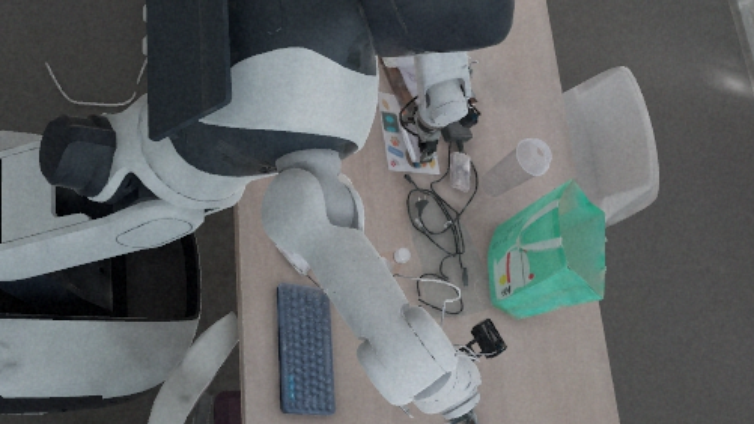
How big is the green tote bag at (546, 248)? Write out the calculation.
Physical span ~ 28.7 cm
Opposite edges: (487, 262), (604, 235)
Span in the image = sqrt((604 - 487)**2 + (262 - 235)**2) = 120 px
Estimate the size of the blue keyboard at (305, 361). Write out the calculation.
Physical span ~ 26.7 cm
Opposite edges: (301, 285), (308, 414)
Span in the image = sqrt((308 - 301)**2 + (414 - 285)**2) = 129 px
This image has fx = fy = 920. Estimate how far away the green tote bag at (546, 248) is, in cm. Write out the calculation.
Distance from the camera = focal length * physical span / span in the image = 920 * 28.7 / 120 = 220.0 cm
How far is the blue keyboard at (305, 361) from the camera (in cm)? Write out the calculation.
Distance from the camera = focal length * physical span / span in the image = 920 * 26.7 / 129 = 190.4 cm
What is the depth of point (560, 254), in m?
2.030
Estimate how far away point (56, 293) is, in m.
2.021
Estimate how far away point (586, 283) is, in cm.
204.3
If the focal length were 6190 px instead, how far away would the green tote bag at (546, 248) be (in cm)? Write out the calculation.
Distance from the camera = focal length * physical span / span in the image = 6190 * 28.7 / 120 = 1480.4 cm
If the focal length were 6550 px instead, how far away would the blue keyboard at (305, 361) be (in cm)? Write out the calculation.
Distance from the camera = focal length * physical span / span in the image = 6550 * 26.7 / 129 = 1355.7 cm
